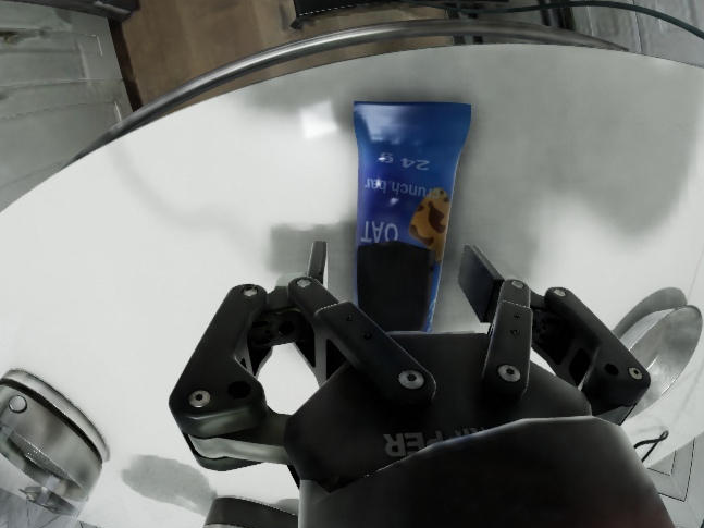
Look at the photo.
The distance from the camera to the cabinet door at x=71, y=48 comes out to 53 cm.
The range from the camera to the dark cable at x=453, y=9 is 55 cm.
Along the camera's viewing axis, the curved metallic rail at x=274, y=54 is 21 cm out.
